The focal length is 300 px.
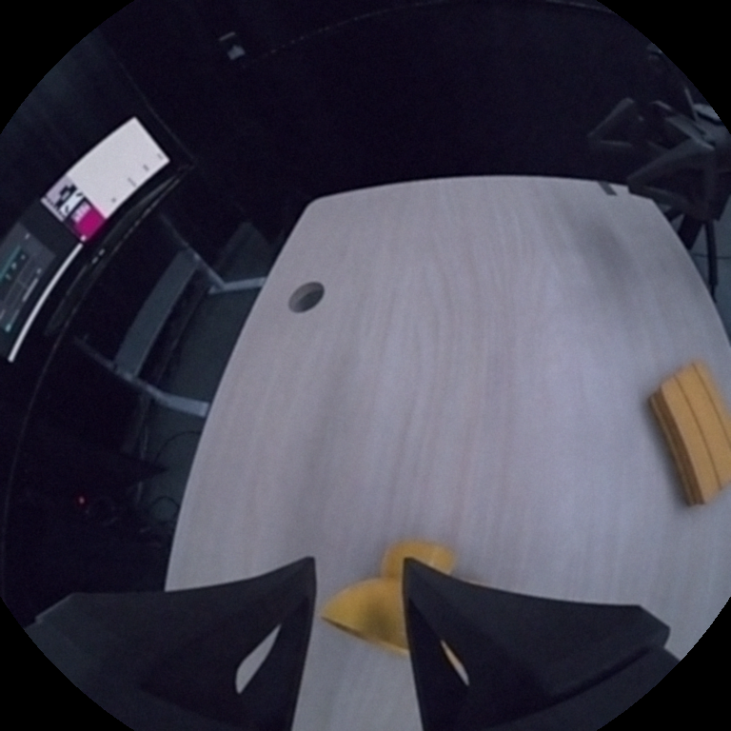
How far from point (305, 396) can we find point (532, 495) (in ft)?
0.712

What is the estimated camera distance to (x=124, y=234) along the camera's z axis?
0.693 metres

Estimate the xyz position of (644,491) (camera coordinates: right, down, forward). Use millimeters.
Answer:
(214, 97, 142)

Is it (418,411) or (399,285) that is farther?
(399,285)

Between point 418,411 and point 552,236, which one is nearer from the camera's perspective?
point 418,411

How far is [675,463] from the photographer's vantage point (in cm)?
13.4

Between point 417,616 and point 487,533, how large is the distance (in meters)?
0.146

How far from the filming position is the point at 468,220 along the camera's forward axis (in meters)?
0.334

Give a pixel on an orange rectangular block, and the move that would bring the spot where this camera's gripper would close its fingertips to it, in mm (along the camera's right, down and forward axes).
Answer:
(681, 399), offset (251, -40, 58)

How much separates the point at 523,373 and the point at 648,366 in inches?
5.09

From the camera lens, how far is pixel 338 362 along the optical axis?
28.9 cm

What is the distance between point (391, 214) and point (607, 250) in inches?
11.52

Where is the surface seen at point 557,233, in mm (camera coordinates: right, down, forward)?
(230, -158, 282)

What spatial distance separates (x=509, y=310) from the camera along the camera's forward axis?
25.6 cm

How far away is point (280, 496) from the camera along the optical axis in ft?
0.786

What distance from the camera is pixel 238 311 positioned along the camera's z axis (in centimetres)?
143.6

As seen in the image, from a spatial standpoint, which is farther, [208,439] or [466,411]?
[208,439]

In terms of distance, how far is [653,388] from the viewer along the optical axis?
0.565 ft
